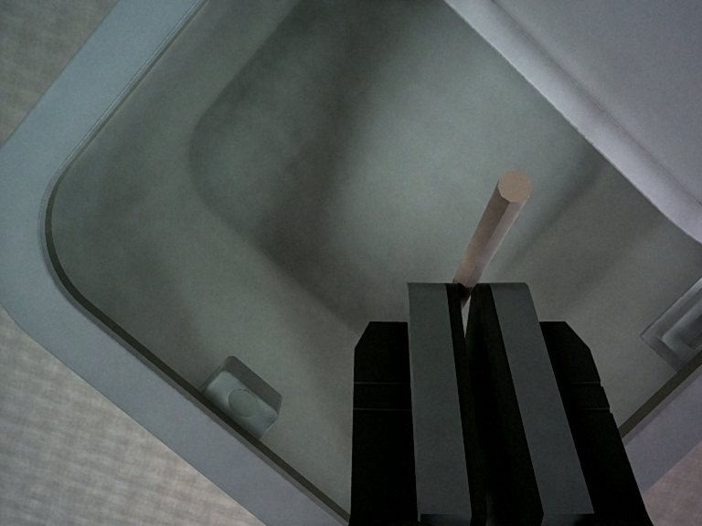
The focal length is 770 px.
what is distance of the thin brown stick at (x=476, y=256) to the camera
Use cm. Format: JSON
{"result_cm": 9}

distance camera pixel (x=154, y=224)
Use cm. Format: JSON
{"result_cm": 24}

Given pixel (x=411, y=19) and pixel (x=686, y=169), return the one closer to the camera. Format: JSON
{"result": "pixel (x=686, y=169)"}

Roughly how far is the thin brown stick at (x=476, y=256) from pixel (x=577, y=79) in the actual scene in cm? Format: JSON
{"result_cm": 9}

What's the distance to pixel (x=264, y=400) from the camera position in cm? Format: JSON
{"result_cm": 16}

